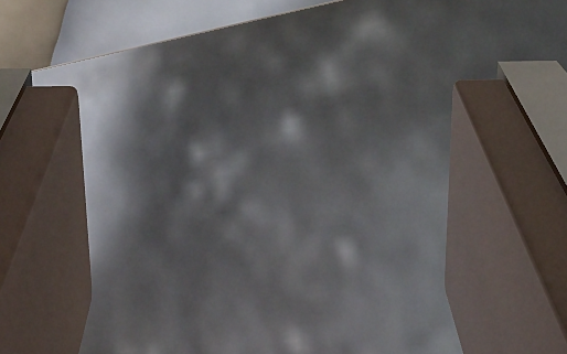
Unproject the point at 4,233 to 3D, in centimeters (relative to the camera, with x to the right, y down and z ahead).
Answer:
(-1.3, 0.3, 6.1)

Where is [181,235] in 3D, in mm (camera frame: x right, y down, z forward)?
(-16, 9, 201)

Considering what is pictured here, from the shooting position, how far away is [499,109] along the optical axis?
0.075 metres

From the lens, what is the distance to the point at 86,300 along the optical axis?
0.083 metres

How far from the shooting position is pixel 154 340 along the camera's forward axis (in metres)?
0.201

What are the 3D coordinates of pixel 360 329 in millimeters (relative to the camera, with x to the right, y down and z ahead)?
(11, 22, 185)

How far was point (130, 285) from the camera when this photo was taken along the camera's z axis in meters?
0.204

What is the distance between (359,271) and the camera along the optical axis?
0.186m

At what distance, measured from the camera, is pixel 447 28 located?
0.184 m

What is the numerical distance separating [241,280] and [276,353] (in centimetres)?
1.2

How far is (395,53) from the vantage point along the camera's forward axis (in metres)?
0.188

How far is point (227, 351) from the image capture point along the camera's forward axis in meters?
0.195

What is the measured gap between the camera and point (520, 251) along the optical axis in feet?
0.199

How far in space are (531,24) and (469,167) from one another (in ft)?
0.354

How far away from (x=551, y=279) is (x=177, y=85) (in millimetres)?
153

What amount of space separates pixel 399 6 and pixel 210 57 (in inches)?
1.27
